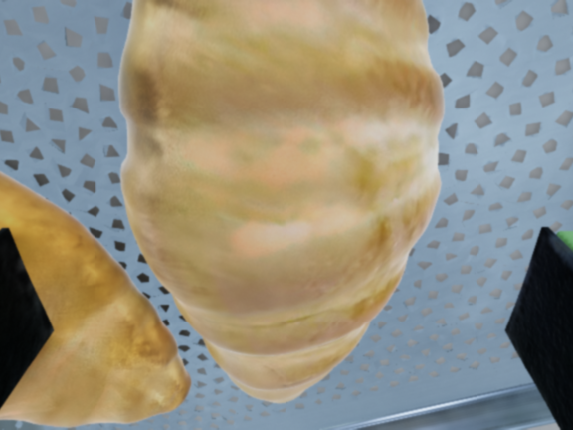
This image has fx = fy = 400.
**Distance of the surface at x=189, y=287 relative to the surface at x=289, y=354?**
3.2 centimetres

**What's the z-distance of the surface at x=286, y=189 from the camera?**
6.4 centimetres

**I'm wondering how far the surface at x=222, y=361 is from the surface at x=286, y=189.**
6.2 centimetres

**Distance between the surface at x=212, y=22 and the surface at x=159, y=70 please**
1.2 centimetres

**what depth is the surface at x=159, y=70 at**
6.6 centimetres

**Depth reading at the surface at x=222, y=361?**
10.6 centimetres

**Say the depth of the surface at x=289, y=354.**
9.2 centimetres

